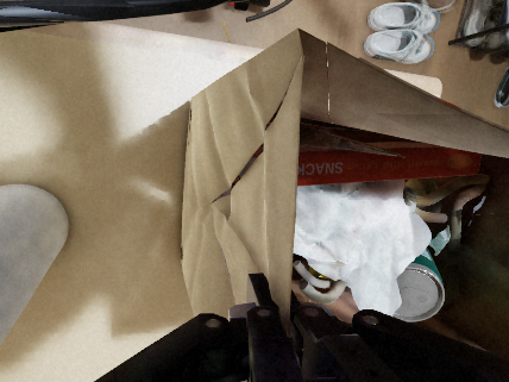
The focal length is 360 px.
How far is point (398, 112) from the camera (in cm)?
13.8
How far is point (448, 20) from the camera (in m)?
1.30
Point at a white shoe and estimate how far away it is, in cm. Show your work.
Pixel: (416, 42)
Endpoints: (362, 45), (433, 45)
Span in the image = 433 - 362 = 71 px
Real span ≈ 26.0 cm
Distance = focal length × real span / span in the image = 360 × 26.0 / 71 = 131.8 cm
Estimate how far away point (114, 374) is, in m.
0.09
